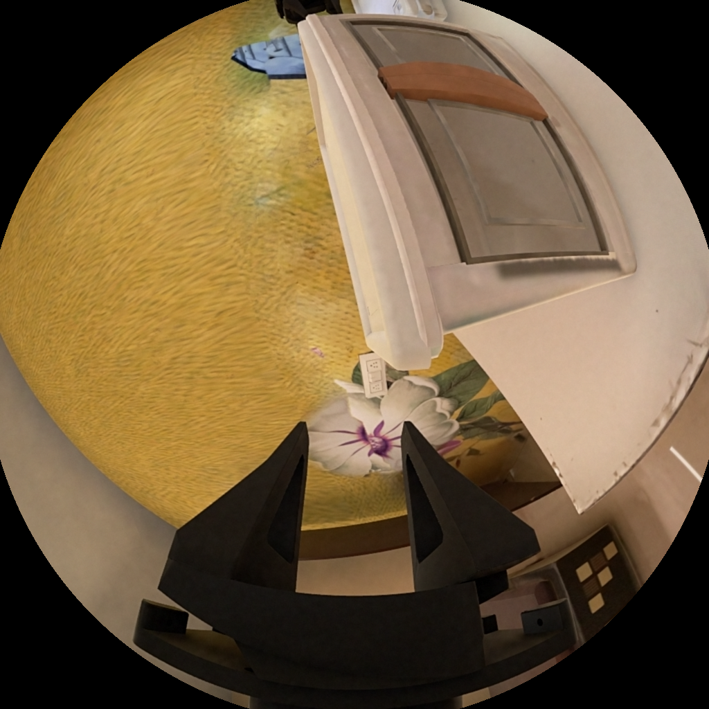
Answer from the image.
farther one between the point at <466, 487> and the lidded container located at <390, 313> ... lidded container located at <390, 313>
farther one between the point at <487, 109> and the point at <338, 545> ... point at <338, 545>
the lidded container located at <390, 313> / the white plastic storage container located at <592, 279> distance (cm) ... 18
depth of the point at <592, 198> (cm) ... 13
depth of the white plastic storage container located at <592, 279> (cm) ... 14
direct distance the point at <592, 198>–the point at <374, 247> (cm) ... 22
